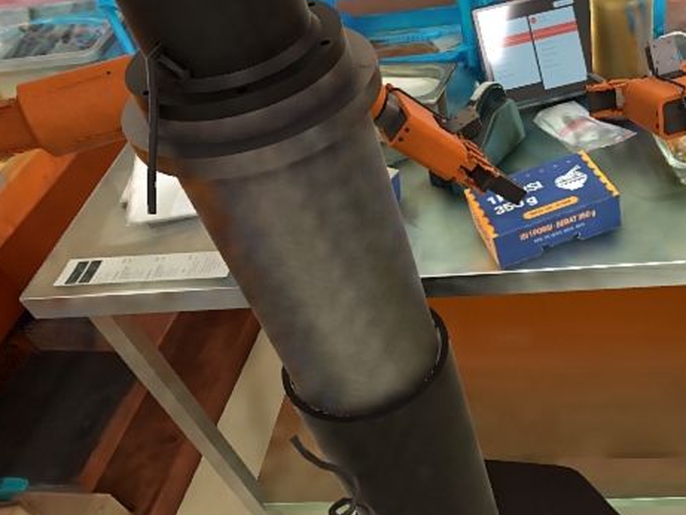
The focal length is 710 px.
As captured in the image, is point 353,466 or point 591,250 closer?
point 353,466

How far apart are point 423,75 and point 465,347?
2.438 ft

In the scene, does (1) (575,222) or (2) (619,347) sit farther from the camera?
(2) (619,347)

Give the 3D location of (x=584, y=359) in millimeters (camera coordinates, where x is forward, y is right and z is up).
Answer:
(1559, 551, -230)

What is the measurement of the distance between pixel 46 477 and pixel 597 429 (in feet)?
4.370

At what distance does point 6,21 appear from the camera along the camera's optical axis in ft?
5.849

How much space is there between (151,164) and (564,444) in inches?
46.58

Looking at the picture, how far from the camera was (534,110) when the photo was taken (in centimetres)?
115.1

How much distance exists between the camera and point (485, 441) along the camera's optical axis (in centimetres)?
147.3

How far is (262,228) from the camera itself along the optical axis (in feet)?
1.614

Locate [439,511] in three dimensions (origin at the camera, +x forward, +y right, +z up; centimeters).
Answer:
(70.6, 9.7, -26.2)

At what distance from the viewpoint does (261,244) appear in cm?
50.2

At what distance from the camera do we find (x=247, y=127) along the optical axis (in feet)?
1.470

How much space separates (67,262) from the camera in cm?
116.8

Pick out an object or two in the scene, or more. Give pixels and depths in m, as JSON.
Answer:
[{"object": "blue food box", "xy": [518, 229], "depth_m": 0.870}]

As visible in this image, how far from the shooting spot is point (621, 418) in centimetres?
140.6

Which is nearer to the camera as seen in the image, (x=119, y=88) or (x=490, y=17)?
(x=119, y=88)

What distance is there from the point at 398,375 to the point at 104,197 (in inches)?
32.40
